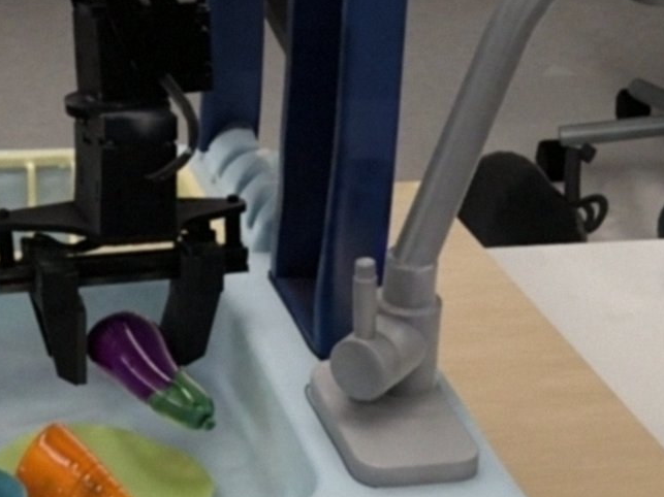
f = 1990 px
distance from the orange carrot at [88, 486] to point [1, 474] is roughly 4.7 cm
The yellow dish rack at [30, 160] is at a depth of 91.8 cm.
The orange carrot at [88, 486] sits 73.1 cm from the camera.
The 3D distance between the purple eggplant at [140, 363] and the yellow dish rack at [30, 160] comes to 19.3 cm.
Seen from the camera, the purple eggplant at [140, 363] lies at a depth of 75.7 cm.
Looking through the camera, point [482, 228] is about 270.7 cm away.
